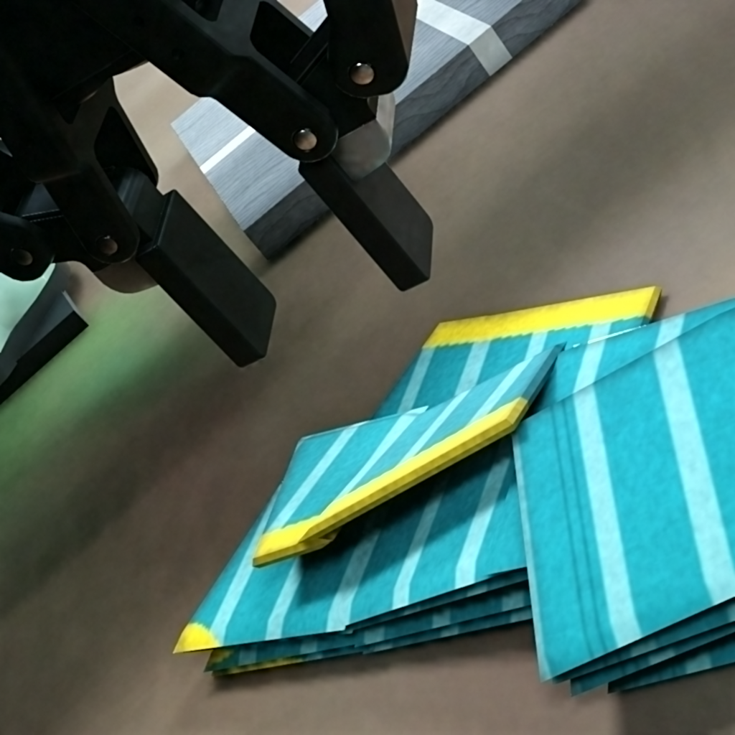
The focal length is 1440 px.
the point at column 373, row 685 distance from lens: 42.7 centimeters
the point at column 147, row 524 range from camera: 58.7 centimeters
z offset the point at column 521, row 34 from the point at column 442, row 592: 29.9 centimeters
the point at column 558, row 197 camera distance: 57.4 centimeters
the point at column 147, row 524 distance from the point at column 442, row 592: 21.7 centimeters
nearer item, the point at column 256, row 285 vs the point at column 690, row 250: the point at column 256, row 285
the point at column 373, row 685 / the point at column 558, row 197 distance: 23.1 centimeters
